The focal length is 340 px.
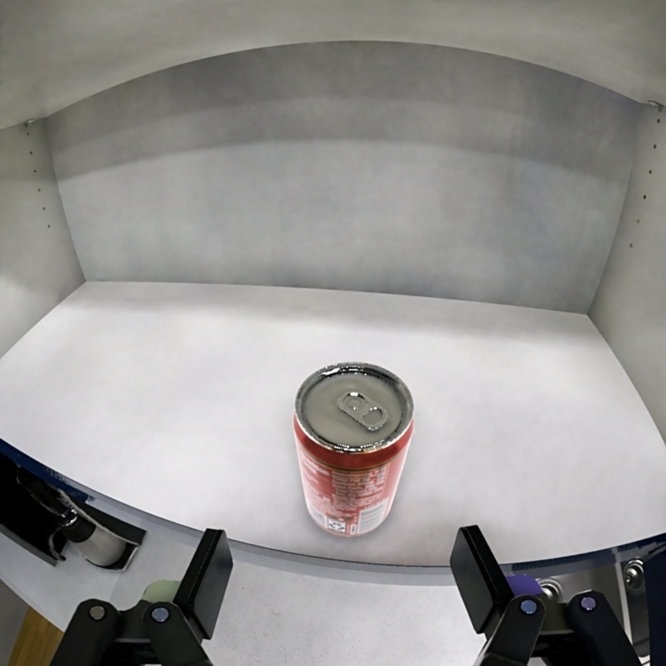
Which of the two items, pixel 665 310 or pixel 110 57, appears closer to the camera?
pixel 110 57

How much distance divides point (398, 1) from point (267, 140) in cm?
22.9

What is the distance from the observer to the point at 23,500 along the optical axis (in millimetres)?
505

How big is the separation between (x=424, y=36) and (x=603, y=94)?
0.732ft

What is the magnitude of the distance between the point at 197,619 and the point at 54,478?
0.291 m

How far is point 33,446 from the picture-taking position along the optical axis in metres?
0.225

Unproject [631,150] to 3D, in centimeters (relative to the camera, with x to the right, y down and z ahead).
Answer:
(36.3, -22.2, 25.5)

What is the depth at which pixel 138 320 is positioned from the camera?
1.298 feet

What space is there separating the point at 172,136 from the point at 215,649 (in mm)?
974

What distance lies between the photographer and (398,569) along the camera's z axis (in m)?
0.179

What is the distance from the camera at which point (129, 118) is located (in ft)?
1.078

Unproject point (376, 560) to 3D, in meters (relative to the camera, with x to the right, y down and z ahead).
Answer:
(0.027, 0.141, 0.177)

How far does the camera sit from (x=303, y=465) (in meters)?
0.157

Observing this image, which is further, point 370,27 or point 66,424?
point 66,424

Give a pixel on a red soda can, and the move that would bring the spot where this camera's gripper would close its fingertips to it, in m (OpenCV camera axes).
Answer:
[330,420], offset (-0.005, -0.039, 0.026)

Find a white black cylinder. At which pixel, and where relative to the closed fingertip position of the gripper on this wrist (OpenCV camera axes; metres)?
[93, 543], offset (-0.587, 0.435, 0.447)

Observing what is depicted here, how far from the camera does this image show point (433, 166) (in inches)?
13.04

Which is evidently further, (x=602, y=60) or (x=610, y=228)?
(x=610, y=228)

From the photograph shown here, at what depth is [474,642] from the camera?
0.494m
